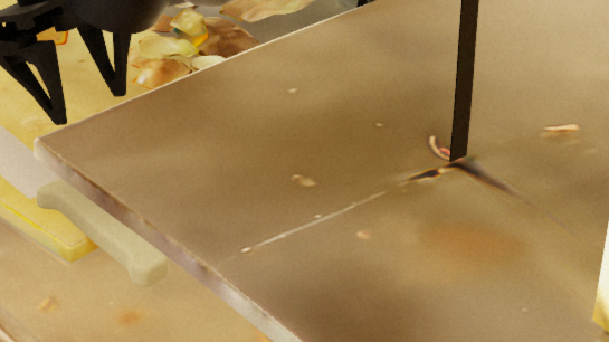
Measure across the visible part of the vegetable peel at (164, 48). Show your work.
Physical size ≈ 5.1 cm
Edge pixels: (139, 48), (195, 48)
Size in the image = 195 − 139 = 56 px
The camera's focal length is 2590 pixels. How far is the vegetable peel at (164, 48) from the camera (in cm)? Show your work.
Depth = focal length × physical size ÷ size in the image = 2590 × 5.1 ÷ 56 = 235.9 cm
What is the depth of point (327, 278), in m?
1.659
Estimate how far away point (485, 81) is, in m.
1.851
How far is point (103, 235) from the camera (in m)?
2.134
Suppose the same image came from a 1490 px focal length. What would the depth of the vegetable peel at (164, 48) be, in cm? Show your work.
Depth = focal length × physical size ÷ size in the image = 1490 × 5.1 ÷ 56 = 135.7 cm
